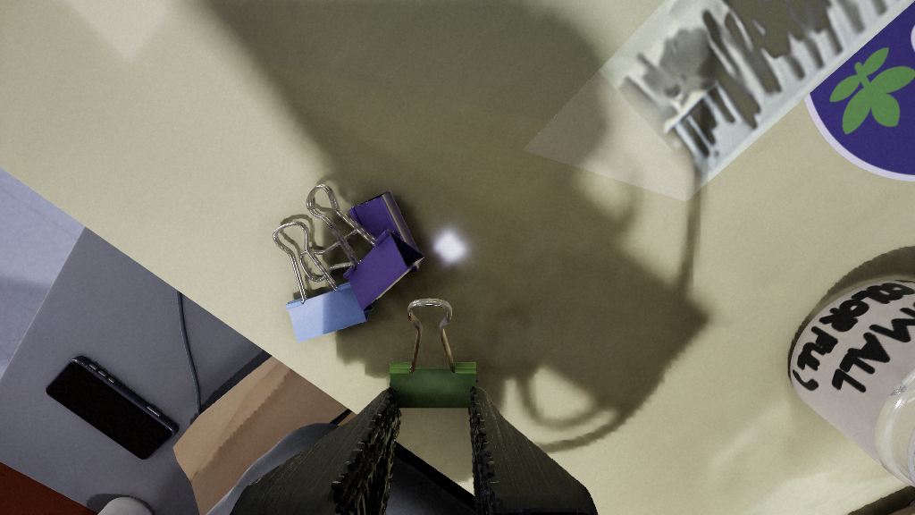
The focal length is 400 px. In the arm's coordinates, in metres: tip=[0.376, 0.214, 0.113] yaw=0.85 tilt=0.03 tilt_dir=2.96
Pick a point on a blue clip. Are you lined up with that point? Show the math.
Blue clip: at (311, 325)
Where the gripper would land: (439, 360)
Offset right in the image ~ -0.054 m
Offset up in the image ~ 0.025 m
Image right, in the arm's axes = (cos(yaw), sin(yaw)) = (cos(0.85), sin(0.85)) = (0.660, 0.751)
Image up, in the arm's axes = (-sin(yaw), cos(yaw)) = (-0.751, 0.660)
Move = offset right * image right + offset up * image up = -0.054 * (0.660, 0.751) + 0.025 * (-0.751, 0.660) = (-0.054, -0.024) m
Target = tip + move = (0.376, 0.214) + (-0.054, -0.024) = (0.322, 0.190) m
Distance to move = sqrt((-0.054)**2 + (-0.024)**2) = 0.059 m
Lined up (within 0.02 m)? 0.059 >= 0.02, so no
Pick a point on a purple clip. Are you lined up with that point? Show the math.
Purple clip: at (382, 257)
Where the gripper would land: (439, 360)
Offset right in the image ~ -0.019 m
Offset up in the image ~ 0.058 m
Image right, in the arm's axes = (cos(yaw), sin(yaw)) = (cos(0.85), sin(0.85)) = (0.660, 0.751)
Image up, in the arm's axes = (-sin(yaw), cos(yaw)) = (-0.751, 0.660)
Move = offset right * image right + offset up * image up = -0.019 * (0.660, 0.751) + 0.058 * (-0.751, 0.660) = (-0.056, 0.024) m
Target = tip + move = (0.376, 0.214) + (-0.056, 0.024) = (0.320, 0.238) m
Distance to move = sqrt((-0.056)**2 + 0.024**2) = 0.061 m
Lined up (within 0.02 m)? 0.061 >= 0.02, so no
